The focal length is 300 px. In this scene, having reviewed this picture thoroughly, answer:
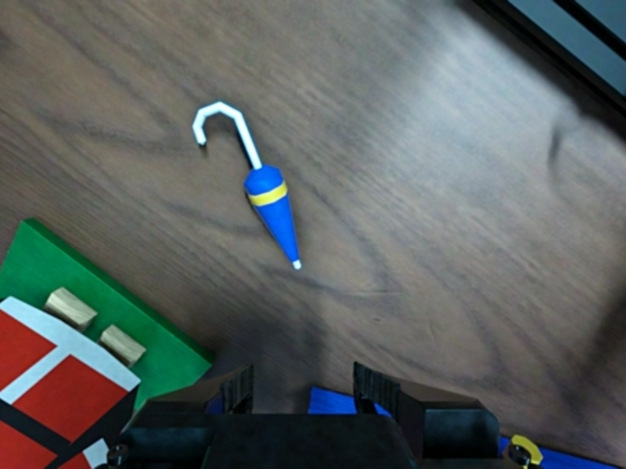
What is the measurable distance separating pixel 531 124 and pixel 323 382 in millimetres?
245

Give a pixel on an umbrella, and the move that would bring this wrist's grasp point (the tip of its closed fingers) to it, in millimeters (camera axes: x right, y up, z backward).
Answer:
(274, 189), offset (-20, 102, -35)

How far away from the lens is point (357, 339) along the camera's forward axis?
25.2cm

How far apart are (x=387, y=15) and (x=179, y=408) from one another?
208mm

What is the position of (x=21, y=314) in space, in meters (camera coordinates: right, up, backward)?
(-0.220, -0.061, -0.213)

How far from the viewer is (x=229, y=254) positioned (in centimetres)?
23.6

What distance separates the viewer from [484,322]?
9.26 inches

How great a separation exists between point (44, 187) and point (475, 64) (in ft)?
1.047

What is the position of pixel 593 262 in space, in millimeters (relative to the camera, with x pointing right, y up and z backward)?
(181, -19, -212)

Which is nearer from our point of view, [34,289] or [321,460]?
[321,460]

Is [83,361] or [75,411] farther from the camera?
[83,361]

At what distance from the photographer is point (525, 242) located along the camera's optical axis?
21.1cm

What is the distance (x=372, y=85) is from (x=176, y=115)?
130mm

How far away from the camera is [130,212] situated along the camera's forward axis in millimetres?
231

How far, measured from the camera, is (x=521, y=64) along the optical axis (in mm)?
176

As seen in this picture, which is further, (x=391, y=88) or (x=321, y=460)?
(x=391, y=88)

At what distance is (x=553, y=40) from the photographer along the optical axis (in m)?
0.156

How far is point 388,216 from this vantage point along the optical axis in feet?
0.700
